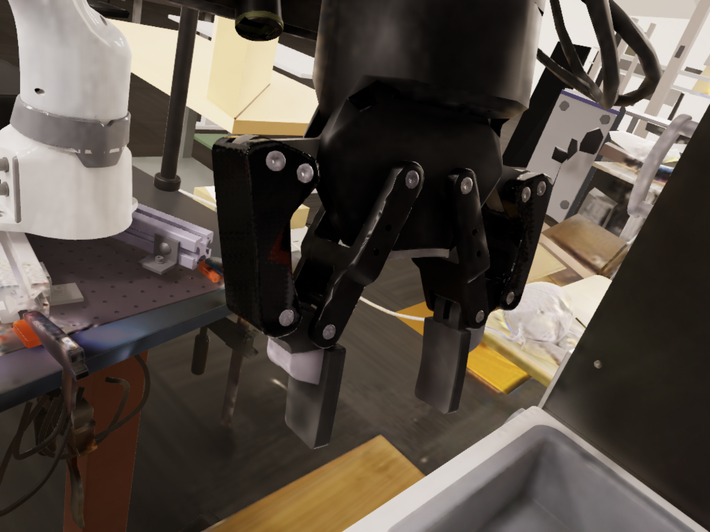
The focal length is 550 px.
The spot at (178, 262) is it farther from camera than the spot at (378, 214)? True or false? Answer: true
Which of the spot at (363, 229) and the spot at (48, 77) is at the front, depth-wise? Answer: the spot at (363, 229)
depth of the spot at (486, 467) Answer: 46.7 centimeters
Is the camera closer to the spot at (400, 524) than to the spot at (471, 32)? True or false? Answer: false
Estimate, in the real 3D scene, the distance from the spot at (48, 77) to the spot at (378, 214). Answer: 54.3 centimeters
